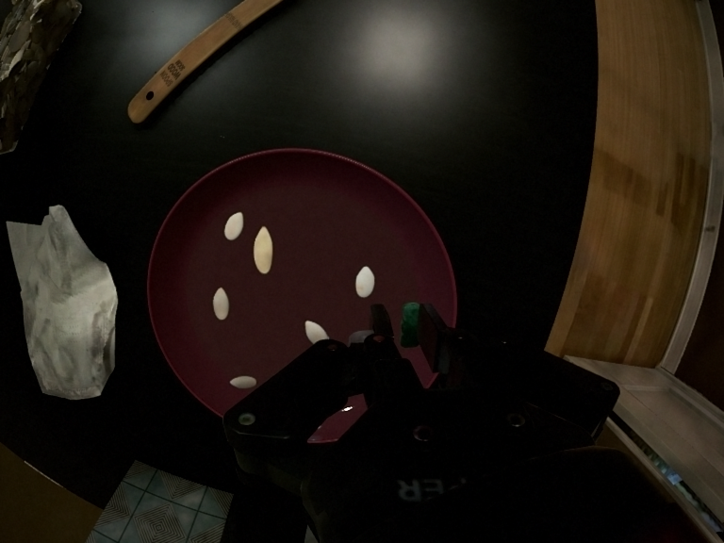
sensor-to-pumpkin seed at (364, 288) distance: 185mm
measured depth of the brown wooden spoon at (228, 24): 139mm
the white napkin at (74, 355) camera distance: 189mm
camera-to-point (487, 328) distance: 203mm
